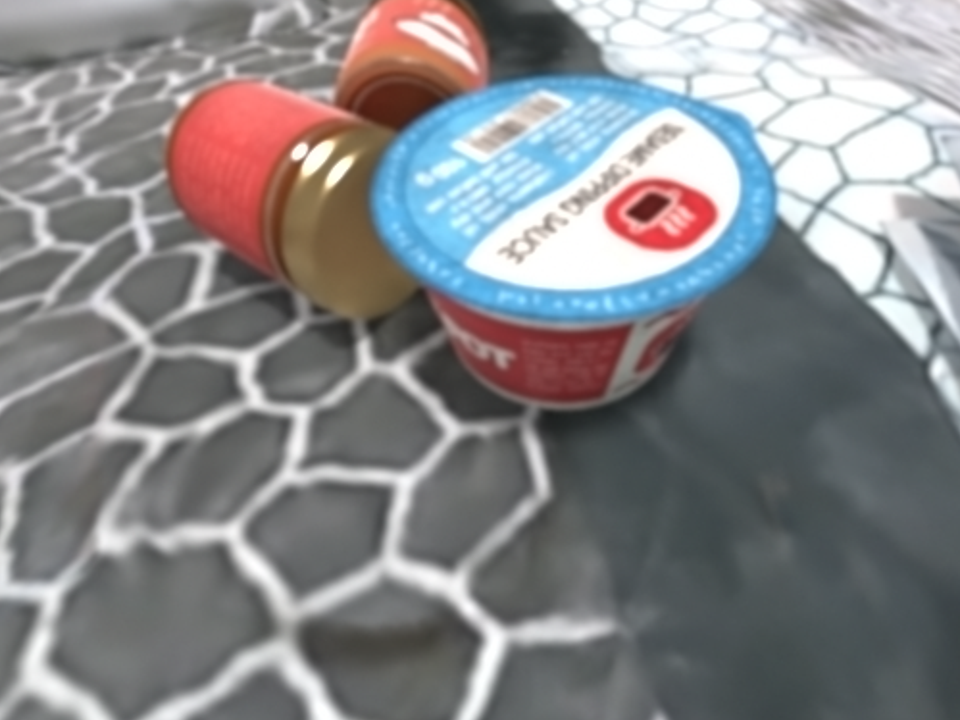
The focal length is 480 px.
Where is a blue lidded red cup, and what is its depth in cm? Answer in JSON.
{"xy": [580, 251], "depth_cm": 8.5}
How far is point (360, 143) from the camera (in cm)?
10.7
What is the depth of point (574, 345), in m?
0.090
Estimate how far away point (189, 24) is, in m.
0.252
